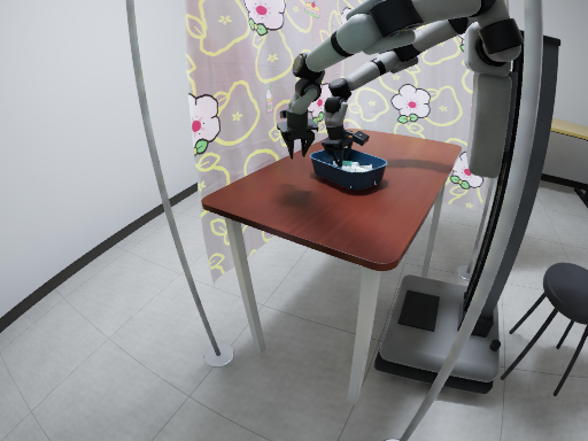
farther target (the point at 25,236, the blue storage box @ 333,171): The point at 25,236
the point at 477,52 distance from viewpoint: 56 cm
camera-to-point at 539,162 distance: 64 cm
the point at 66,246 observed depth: 171 cm
